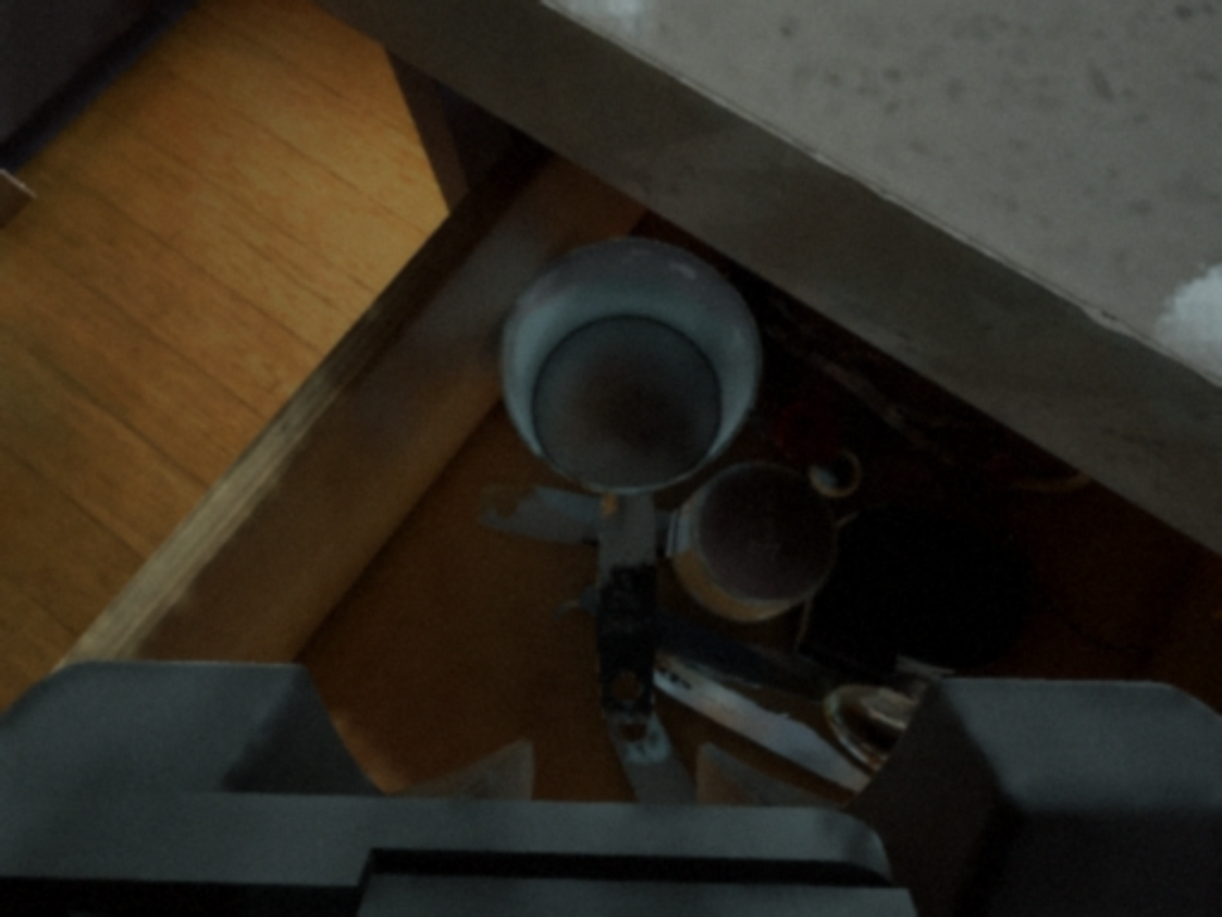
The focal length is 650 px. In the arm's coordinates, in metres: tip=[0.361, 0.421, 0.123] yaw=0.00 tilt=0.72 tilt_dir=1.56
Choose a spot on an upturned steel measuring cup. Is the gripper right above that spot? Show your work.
Upturned steel measuring cup: pixel (757, 528)
Spot straight below the gripper: (614, 717)
Gap right in the picture ~ 0.043 m
Gap up in the picture ~ 0.060 m
Picture right, in the arm's axes = (cos(yaw), sin(yaw)) = (cos(0.00), sin(0.00)) = (1.000, 0.000)
Picture up, in the arm's axes = (-sin(yaw), cos(yaw)) = (0.000, 1.000)
Move = gap right * picture right + gap up * picture up = 0.043 * (1.000, 0.000) + 0.060 * (0.000, 1.000) = (0.043, 0.060) m
Goal = tip + move = (0.361, 0.421) + (0.043, 0.060) = (0.404, 0.481) m
Length of the move = sqrt(0.043**2 + 0.060**2) = 0.074 m
Lined up (within 0.02 m)? 0.074 >= 0.02, so no
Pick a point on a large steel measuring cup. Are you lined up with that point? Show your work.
Large steel measuring cup: pixel (600, 328)
Spot straight below the gripper: (614, 717)
Gap right in the picture ~ -0.009 m
Gap up in the picture ~ 0.145 m
Picture right, in the arm's axes = (cos(yaw), sin(yaw)) = (cos(0.00), sin(0.00)) = (1.000, 0.000)
Picture up, in the arm's axes = (-sin(yaw), cos(yaw)) = (0.000, 1.000)
Move = gap right * picture right + gap up * picture up = -0.009 * (1.000, 0.000) + 0.145 * (0.000, 1.000) = (-0.009, 0.145) m
Goal = tip + move = (0.361, 0.421) + (-0.009, 0.145) = (0.352, 0.566) m
Length of the move = sqrt((-0.009)**2 + 0.145**2) = 0.145 m
Lined up (within 0.02 m)? 0.145 >= 0.02, so no
